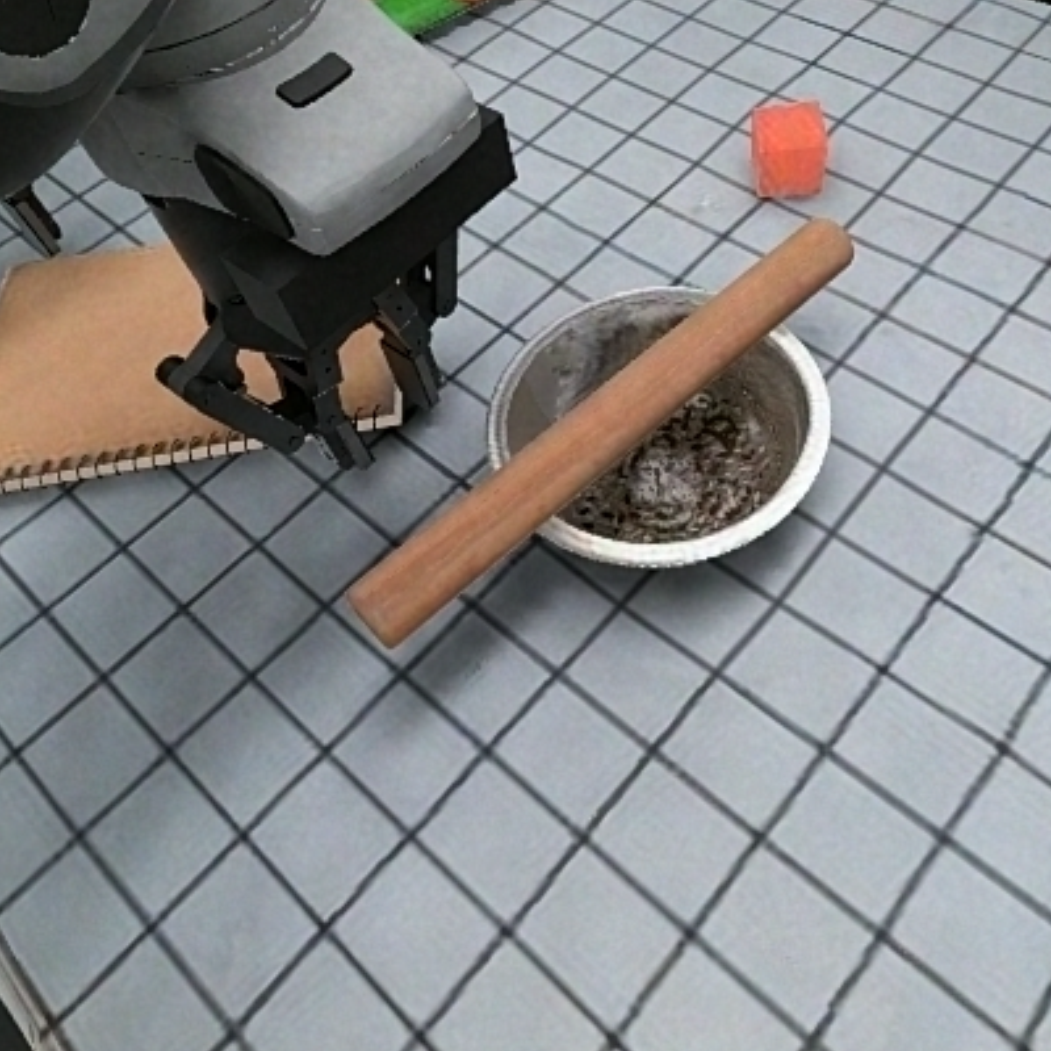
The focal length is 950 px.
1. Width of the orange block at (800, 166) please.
4.1 cm.
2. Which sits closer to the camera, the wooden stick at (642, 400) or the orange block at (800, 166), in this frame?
The wooden stick.
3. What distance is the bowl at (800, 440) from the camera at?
38.5 cm.
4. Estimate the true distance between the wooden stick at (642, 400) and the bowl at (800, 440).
7.1 cm.
